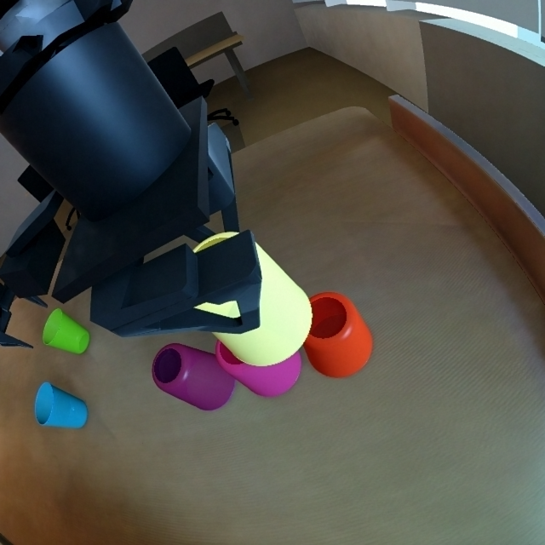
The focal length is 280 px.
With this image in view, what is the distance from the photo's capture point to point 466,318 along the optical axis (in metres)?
0.258

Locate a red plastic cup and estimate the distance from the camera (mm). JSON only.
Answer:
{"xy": [345, 349], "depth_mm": 232}

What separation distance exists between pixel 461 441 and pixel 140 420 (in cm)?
41.3

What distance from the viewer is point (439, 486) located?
0.588ft

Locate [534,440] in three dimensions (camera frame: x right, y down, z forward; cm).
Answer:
(26.9, 17.3, 15.5)

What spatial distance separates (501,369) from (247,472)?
0.302 m

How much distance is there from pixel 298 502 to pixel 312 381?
14.0cm

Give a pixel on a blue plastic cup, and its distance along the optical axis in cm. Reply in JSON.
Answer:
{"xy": [53, 405], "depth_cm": 30.7}

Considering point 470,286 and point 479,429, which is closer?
point 479,429

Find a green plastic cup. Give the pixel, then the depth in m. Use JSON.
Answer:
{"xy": [63, 335], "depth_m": 0.406}

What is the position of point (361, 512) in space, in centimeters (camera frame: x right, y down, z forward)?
(8.9, 23.9, 19.4)

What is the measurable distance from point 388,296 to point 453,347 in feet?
0.325

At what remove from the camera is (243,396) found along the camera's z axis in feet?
1.019

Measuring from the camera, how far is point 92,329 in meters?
0.486

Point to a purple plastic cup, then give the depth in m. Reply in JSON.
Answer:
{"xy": [205, 377], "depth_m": 0.280}

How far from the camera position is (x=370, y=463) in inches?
8.70

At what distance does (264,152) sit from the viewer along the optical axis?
0.573 metres

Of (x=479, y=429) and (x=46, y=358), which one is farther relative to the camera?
(x=46, y=358)

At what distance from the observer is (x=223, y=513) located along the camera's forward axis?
0.767 ft

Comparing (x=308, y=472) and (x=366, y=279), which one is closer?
(x=308, y=472)

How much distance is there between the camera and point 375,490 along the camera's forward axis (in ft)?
0.666
